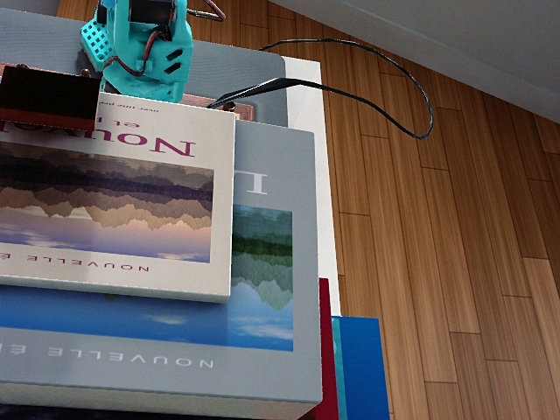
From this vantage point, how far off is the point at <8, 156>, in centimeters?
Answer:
29.6 centimeters
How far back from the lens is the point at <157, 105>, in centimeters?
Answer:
33.3 centimeters
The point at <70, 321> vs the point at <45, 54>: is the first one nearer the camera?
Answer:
Yes
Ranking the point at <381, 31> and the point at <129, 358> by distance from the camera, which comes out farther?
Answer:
The point at <381, 31>
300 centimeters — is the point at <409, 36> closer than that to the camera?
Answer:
Yes
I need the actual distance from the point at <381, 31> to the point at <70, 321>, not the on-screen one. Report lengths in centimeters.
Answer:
181.8 centimeters
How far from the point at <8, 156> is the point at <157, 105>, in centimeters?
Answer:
7.9 centimeters
